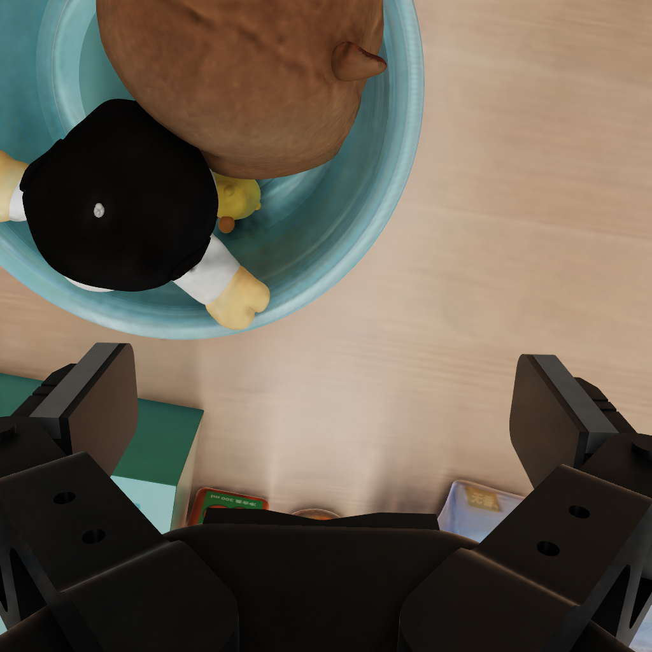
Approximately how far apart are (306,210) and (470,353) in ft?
0.509

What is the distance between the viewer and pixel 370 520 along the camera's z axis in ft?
0.286

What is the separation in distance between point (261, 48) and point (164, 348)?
0.925 feet

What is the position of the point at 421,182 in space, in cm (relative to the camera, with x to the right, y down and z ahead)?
(6.0, -9.0, 41.1)

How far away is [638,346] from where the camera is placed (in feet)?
1.484

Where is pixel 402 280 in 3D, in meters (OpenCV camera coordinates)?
(0.051, -0.030, 0.435)

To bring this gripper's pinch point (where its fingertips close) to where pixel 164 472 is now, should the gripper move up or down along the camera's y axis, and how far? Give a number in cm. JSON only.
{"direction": "down", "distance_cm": 7.6}

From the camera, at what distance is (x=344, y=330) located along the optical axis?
448 mm

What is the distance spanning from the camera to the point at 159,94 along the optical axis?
22.2 cm

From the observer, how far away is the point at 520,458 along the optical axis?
0.141 metres

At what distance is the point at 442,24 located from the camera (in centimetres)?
37.7

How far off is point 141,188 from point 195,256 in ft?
0.125

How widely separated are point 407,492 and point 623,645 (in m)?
0.440

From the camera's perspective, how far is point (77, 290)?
1.134ft

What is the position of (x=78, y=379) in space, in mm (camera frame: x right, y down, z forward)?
(-46, 10, 123)

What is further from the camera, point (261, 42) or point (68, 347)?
point (68, 347)

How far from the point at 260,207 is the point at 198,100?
194mm

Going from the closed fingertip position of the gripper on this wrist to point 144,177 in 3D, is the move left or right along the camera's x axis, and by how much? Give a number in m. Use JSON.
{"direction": "left", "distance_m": 0.064}

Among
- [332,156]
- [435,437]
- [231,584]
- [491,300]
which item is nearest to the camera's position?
[231,584]

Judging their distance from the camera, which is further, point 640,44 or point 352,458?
point 352,458

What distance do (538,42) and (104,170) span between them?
0.276 m

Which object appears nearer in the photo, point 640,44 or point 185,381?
point 640,44

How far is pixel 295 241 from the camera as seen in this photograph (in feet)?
1.229

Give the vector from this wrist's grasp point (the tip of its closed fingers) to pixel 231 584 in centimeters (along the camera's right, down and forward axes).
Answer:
(-1.0, 1.7, -7.9)

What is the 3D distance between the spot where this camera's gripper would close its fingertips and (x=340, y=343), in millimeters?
298

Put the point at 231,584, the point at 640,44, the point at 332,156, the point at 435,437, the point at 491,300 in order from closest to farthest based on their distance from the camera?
1. the point at 231,584
2. the point at 332,156
3. the point at 640,44
4. the point at 491,300
5. the point at 435,437

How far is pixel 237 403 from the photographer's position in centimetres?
46.9
